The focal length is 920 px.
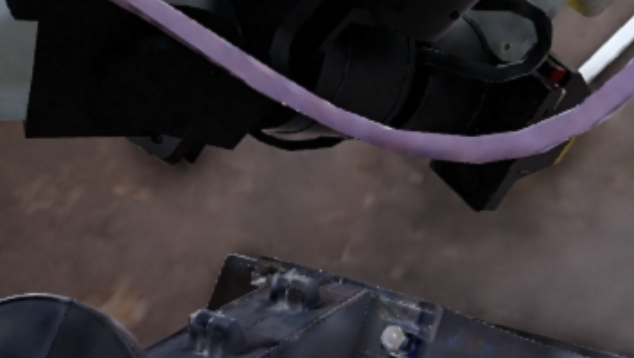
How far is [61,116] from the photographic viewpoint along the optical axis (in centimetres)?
27.7

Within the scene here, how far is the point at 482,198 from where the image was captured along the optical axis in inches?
15.11

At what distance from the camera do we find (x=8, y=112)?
27.0 centimetres

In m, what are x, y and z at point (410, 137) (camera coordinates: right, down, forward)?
(0.023, -0.010, 0.229)

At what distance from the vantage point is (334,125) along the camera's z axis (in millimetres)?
236

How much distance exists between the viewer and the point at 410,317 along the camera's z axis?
0.379 meters

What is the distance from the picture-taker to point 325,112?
23.6cm

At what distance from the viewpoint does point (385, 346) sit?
14.79 inches

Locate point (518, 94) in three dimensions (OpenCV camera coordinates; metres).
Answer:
(0.081, -0.034, 0.373)

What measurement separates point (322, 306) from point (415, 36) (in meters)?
0.122

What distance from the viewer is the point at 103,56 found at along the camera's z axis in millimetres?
262

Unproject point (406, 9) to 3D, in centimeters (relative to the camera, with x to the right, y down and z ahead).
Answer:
(2.8, -5.3, 29.2)

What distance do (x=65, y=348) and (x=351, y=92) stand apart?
0.127 meters

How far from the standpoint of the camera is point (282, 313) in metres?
0.362
